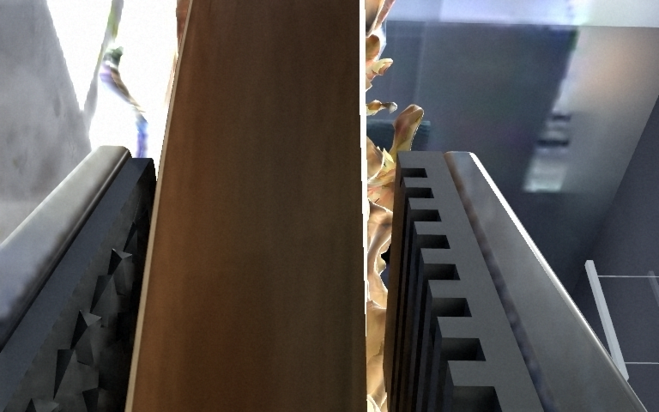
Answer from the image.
If you measured from the camera, would the spot at pixel (374, 352) or the spot at pixel (208, 378) be closer?
A. the spot at pixel (374, 352)
B. the spot at pixel (208, 378)
B
Depth-wise, the spot at pixel (247, 58) or the spot at pixel (25, 409): which comes first?
A. the spot at pixel (25, 409)
B. the spot at pixel (247, 58)
A
the spot at pixel (299, 69) further than 5 inches from cam
A. Yes
B. No
B
